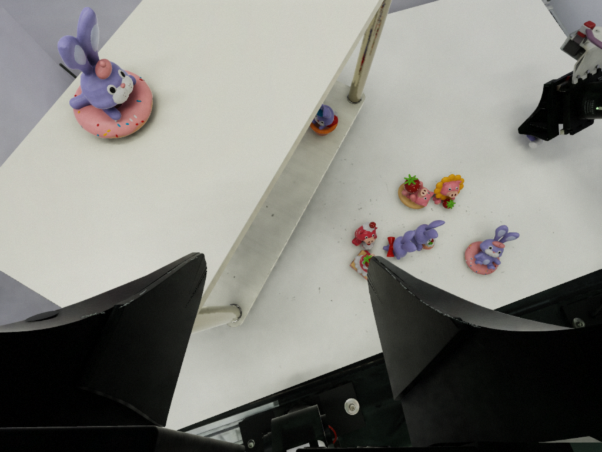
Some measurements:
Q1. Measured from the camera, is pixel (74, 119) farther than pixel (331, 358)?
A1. No

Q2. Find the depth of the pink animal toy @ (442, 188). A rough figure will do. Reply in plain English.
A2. The camera is 57cm from the pink animal toy @ (442, 188).

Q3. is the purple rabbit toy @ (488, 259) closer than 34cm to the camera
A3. No

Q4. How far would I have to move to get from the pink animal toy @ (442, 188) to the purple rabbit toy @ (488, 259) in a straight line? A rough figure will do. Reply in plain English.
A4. It's about 15cm.

